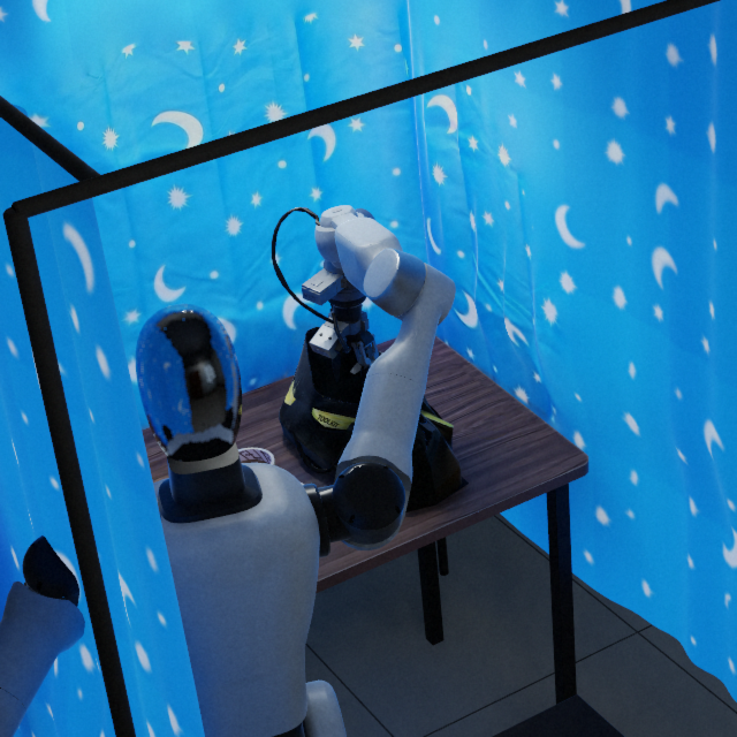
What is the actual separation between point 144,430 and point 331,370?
415mm

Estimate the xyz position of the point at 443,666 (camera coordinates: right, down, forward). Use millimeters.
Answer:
(162, 638, 3744)

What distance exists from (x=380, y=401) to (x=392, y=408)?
2.0 centimetres

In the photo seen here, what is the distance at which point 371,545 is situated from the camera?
2438 mm

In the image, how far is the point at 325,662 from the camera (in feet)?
12.431

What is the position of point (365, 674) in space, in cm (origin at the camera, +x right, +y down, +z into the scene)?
(-0.6, 65.5, 374.5)

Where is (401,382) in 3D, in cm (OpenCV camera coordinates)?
(4.7, 2.0, 248.2)

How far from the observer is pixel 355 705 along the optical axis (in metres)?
3.663

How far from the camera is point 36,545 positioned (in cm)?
234.6

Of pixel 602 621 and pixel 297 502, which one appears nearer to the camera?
pixel 297 502

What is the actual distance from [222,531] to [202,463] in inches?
3.73

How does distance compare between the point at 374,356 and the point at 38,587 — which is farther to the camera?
the point at 374,356

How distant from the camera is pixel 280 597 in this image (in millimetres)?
2340

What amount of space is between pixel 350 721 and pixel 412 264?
54.64 inches

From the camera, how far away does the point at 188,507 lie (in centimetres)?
231.4

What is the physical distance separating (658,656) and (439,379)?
0.849 metres

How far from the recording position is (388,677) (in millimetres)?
3728

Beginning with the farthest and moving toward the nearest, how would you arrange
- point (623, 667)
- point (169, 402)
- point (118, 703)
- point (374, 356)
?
point (623, 667) > point (374, 356) > point (169, 402) > point (118, 703)

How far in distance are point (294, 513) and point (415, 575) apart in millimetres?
1743

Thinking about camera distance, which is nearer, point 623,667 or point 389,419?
point 389,419

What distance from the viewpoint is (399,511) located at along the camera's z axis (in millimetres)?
2393

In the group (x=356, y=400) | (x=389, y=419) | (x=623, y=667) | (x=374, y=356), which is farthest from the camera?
(x=623, y=667)

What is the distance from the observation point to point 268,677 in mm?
2413
